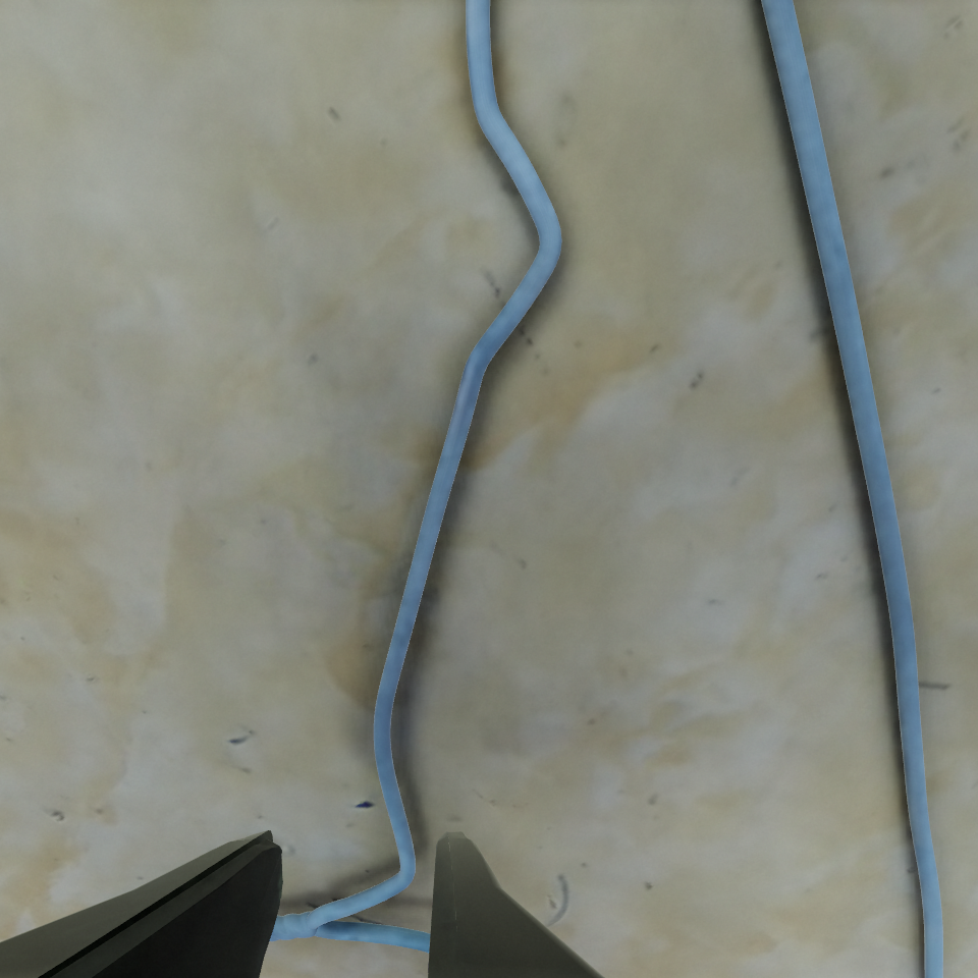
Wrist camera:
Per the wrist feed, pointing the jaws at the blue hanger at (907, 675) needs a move up.
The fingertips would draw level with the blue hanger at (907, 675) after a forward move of 22 mm.
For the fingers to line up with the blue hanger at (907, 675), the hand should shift 111 mm right.
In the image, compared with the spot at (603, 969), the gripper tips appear higher.
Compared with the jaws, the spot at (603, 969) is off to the right.
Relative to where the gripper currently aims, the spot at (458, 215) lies 17 mm right and 99 mm up.
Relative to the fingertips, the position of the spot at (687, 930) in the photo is lower.
